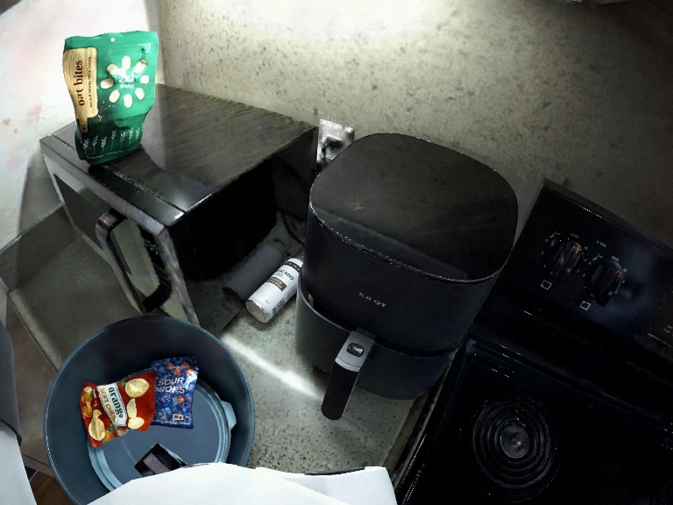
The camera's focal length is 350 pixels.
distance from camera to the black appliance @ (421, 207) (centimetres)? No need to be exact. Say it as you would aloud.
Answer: forty centimetres
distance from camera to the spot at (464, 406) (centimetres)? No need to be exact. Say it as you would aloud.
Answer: forty-eight centimetres
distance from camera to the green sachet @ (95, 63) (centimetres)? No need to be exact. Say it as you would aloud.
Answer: thirty-five centimetres
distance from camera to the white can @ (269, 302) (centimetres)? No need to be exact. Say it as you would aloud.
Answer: fifty-eight centimetres
